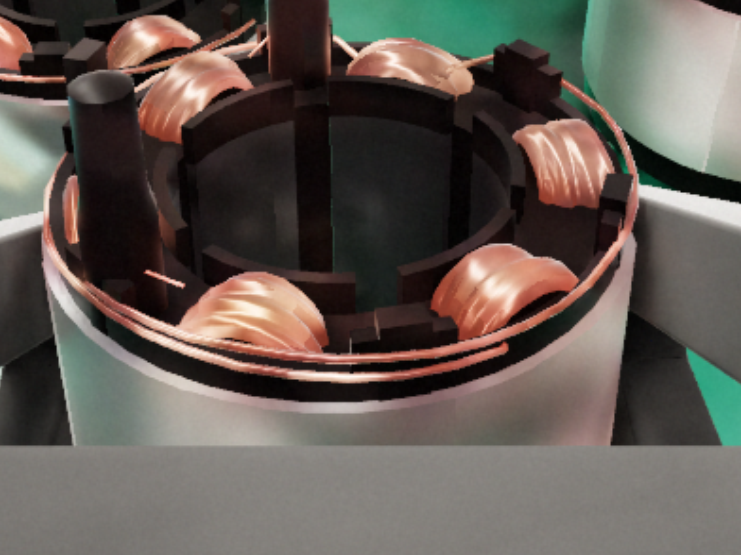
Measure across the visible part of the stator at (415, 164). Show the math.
Physical size ≈ 4.8 cm
Edge pixels: (56, 164), (634, 164)
Apparent size = 634 − 56 = 578 px
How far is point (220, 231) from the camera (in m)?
0.121
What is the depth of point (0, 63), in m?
0.144
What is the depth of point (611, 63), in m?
0.176
